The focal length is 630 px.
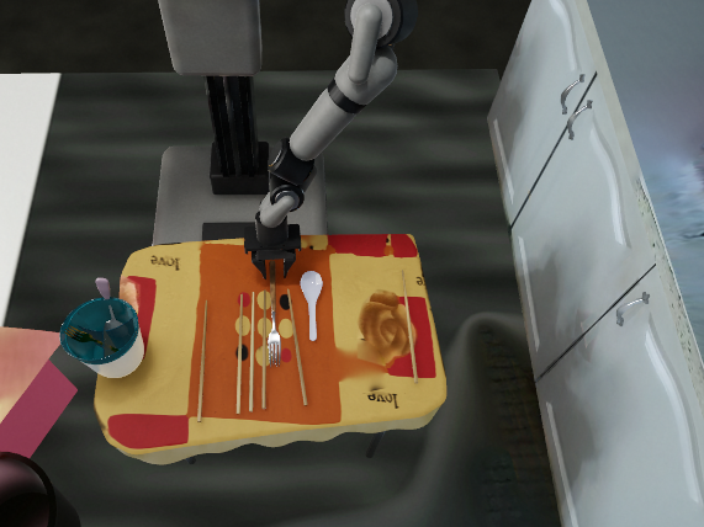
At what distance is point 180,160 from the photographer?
1.799m

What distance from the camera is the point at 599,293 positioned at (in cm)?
130.1

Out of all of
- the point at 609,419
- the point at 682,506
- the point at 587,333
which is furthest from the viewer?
the point at 587,333

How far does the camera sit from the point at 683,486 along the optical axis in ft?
3.343

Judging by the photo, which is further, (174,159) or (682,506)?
(174,159)

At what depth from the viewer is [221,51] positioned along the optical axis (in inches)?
45.55

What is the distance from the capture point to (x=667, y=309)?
106.4 centimetres

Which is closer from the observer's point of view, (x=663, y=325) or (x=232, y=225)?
(x=663, y=325)

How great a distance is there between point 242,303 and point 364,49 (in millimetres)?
546

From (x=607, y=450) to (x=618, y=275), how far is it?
1.144 feet

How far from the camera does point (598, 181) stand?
1.309 meters

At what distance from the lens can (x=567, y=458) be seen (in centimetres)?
145.0

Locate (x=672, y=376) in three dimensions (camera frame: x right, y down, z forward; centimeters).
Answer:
(52.2, 18.4, 105.0)

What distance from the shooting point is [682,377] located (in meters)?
1.023

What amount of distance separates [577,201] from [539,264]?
0.854ft

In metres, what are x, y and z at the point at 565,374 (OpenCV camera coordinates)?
(0.487, 0.255, 1.465)

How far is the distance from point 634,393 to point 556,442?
0.393 m
